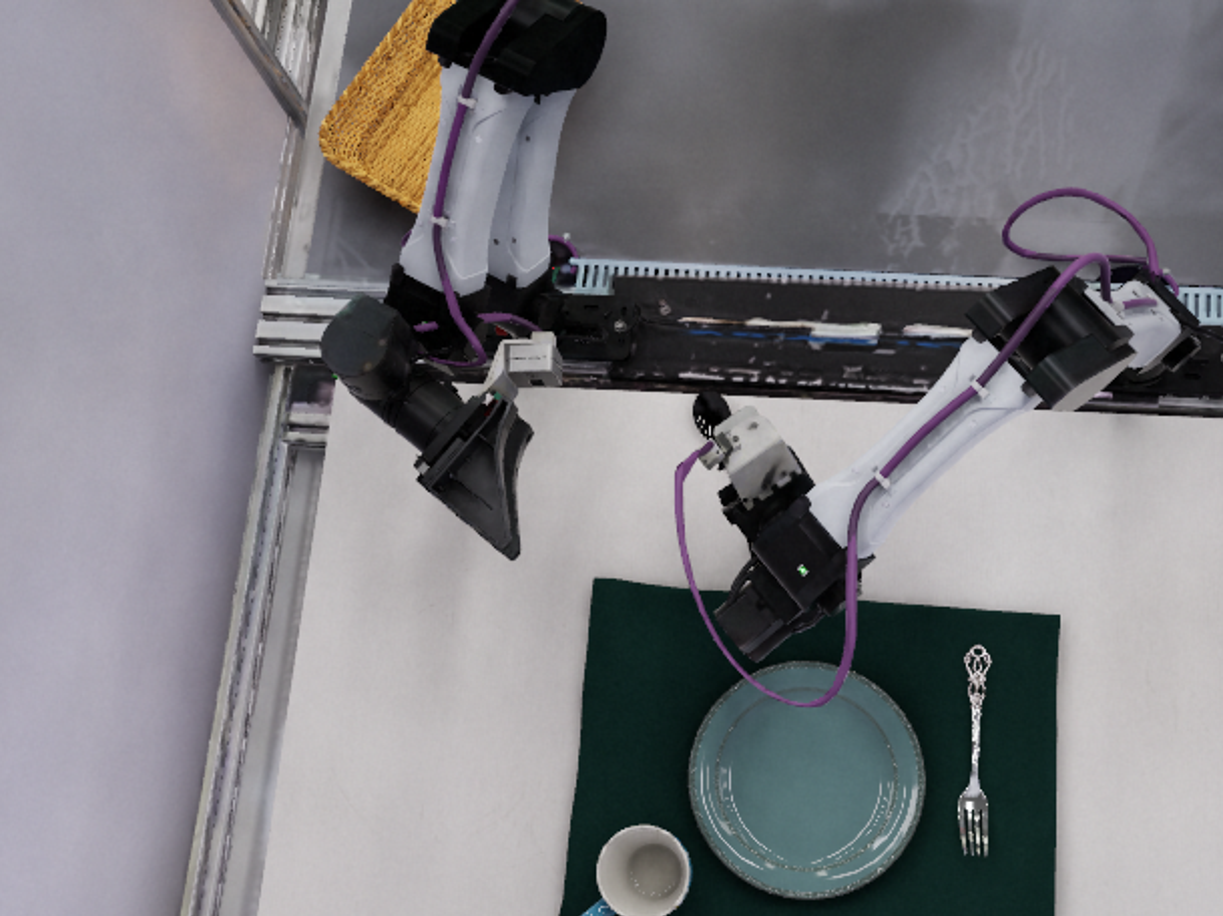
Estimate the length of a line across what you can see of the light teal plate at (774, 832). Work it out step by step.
Physical size ≈ 22.3 cm
Edge pixels: (689, 796), (925, 778)
Size in the image = sqrt((925 - 689)^2 + (796 - 778)^2) = 237 px
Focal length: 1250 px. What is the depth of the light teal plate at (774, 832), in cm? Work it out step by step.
Depth = focal length * physical size / size in the image = 1250 * 22.3 / 237 = 117.6 cm
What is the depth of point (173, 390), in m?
1.21
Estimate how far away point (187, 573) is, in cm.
125.5
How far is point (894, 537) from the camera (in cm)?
125.3
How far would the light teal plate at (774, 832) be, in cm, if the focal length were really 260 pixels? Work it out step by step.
Depth = focal length * physical size / size in the image = 260 * 22.3 / 237 = 24.5 cm
